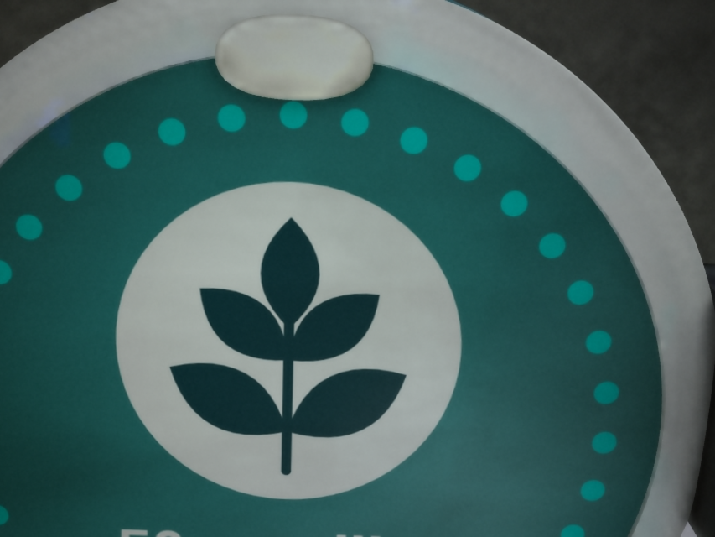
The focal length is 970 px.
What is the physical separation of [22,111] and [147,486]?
0.035 m

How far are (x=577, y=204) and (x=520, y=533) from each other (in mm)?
32

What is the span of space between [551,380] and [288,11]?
0.039 metres

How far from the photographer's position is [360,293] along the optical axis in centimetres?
8.3

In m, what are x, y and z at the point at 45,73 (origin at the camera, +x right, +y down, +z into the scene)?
(-0.025, -0.015, 0.076)

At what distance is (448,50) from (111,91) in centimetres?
2.7

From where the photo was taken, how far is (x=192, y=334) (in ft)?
0.275

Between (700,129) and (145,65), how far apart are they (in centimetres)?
14.5

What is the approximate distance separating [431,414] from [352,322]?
0.011 metres

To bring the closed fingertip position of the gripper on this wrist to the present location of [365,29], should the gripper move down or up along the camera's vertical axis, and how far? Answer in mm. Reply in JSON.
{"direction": "up", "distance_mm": 25}

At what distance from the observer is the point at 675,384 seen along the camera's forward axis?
8.6 cm

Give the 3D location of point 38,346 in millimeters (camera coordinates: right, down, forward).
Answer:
(-28, 7, 84)

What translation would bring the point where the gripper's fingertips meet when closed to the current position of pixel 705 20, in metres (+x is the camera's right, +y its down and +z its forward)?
(0.074, -0.055, 0.083)

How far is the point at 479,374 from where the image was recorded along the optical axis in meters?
0.085

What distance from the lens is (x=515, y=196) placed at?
0.080 meters

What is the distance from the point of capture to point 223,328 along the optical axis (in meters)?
0.084

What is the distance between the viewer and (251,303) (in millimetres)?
83

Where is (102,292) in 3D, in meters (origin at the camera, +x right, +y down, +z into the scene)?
(-0.022, 0.002, 0.082)

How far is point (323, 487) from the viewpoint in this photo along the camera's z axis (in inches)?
3.50

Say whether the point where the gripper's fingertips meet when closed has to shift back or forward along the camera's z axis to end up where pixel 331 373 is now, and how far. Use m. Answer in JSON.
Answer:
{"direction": "back", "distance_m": 0.021}

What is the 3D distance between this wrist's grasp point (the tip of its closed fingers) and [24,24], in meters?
0.109

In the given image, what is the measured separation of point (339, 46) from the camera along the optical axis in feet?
0.246
